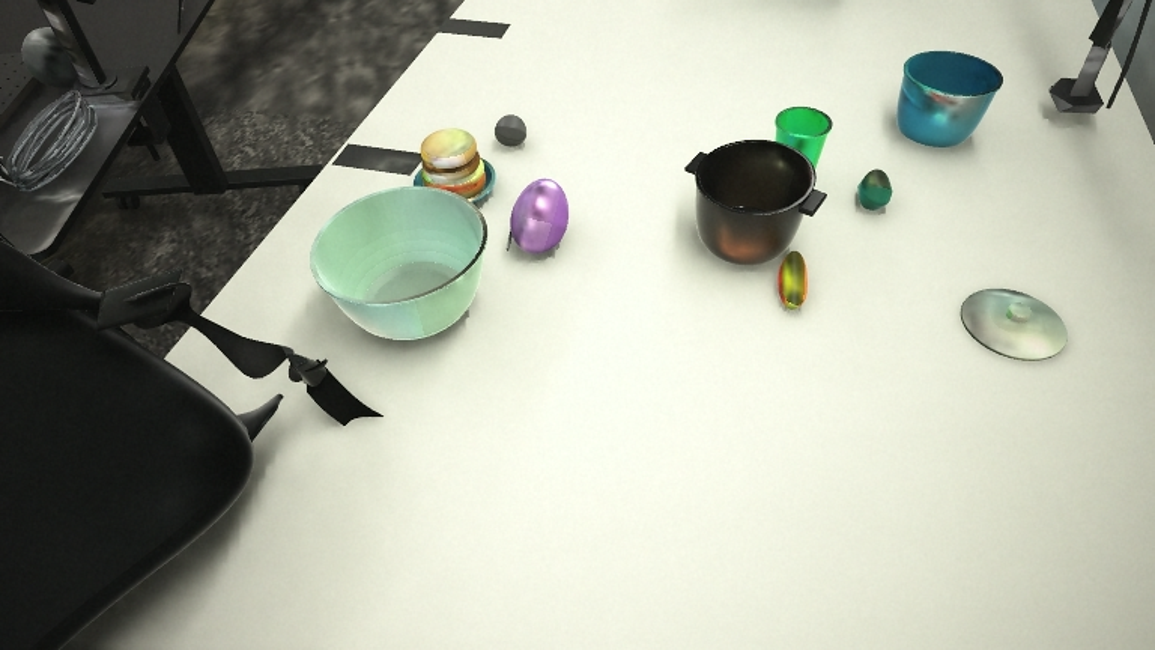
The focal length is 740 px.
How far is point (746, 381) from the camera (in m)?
0.658
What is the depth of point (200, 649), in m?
0.512
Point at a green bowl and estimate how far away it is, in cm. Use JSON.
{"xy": [382, 261], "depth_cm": 75.9}
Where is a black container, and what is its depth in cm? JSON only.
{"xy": [779, 190], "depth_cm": 79.5}
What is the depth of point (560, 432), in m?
0.627
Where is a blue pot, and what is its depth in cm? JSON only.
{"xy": [946, 78], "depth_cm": 92.1}
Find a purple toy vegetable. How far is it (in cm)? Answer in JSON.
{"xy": [534, 217], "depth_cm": 74.4}
